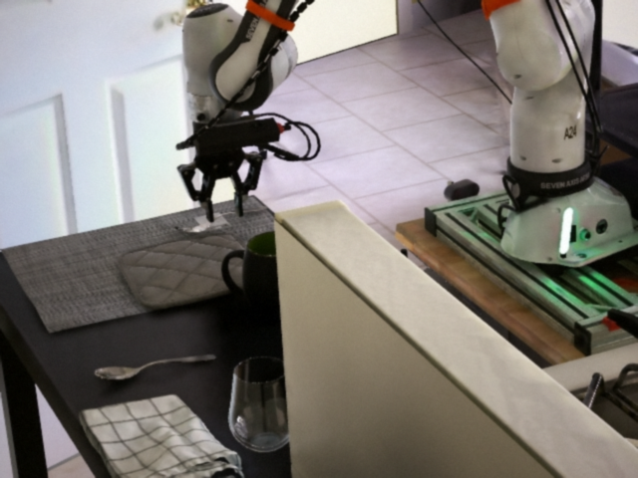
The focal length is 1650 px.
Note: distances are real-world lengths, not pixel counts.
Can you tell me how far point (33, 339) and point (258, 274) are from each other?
34.6cm

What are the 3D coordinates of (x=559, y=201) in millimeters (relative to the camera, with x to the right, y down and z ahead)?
(356, -55, 2445)

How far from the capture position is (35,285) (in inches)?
101.76

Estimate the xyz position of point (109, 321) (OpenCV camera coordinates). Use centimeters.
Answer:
(-31.3, 12.3, 246.4)

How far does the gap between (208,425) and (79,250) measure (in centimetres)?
61.8

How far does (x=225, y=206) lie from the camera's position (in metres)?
2.825

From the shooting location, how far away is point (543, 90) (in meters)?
2.434

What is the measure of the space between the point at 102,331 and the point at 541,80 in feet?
2.417

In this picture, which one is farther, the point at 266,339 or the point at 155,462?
the point at 266,339

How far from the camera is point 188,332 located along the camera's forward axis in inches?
95.27

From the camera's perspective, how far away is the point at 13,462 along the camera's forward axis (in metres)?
2.823

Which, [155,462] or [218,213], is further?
[218,213]

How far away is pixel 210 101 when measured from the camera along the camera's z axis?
2584 millimetres

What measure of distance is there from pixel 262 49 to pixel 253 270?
0.328 metres

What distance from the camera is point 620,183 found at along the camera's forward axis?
267.5 centimetres

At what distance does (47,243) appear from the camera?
272.2cm
